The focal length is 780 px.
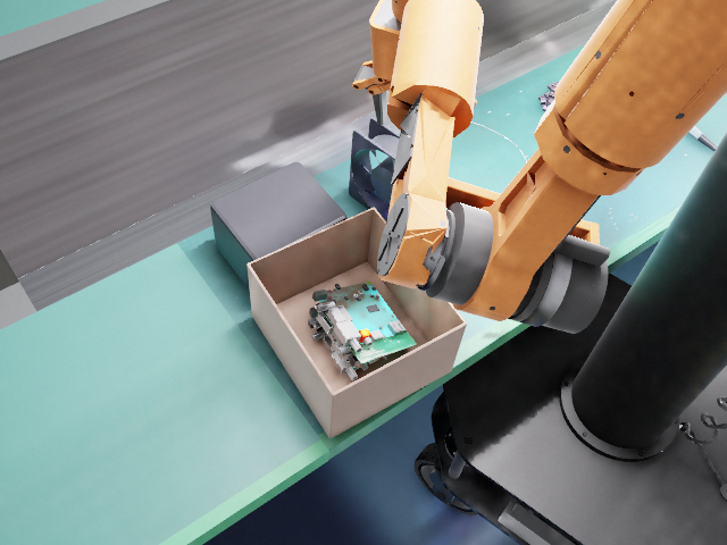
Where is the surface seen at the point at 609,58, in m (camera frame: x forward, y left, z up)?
(0.357, -0.113, 0.098)

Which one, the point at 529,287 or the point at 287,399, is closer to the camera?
the point at 529,287

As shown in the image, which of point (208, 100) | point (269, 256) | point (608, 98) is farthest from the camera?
point (208, 100)

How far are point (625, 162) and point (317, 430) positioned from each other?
624 millimetres

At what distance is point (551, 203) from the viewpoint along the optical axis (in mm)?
430

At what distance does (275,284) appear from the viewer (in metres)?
0.983

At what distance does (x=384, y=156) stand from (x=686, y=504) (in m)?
0.698

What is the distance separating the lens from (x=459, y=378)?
127.3 cm

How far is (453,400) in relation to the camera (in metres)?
1.250

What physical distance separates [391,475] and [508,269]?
118.8cm

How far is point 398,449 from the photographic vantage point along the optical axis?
63.74 inches

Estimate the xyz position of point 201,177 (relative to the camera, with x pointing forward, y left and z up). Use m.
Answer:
(1.151, 0.239, 0.140)

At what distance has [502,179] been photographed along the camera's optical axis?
3.866 feet

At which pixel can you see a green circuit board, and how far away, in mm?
(358, 315), 975 mm

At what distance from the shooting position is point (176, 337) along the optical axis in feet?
3.237

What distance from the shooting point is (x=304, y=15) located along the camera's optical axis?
1.386 m

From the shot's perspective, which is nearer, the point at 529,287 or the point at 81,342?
the point at 529,287

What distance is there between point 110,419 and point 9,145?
1.625 feet
